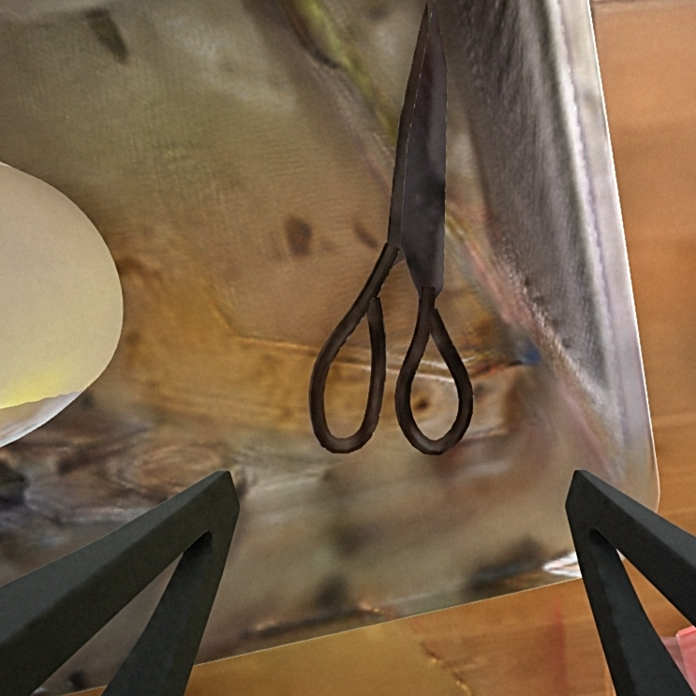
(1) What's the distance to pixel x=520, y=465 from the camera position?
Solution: Roughly 19 cm
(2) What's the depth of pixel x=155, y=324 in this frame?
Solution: Roughly 21 cm
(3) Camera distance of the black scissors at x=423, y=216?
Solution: Roughly 18 cm
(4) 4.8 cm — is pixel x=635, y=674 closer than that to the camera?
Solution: No
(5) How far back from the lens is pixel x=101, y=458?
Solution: Roughly 22 cm
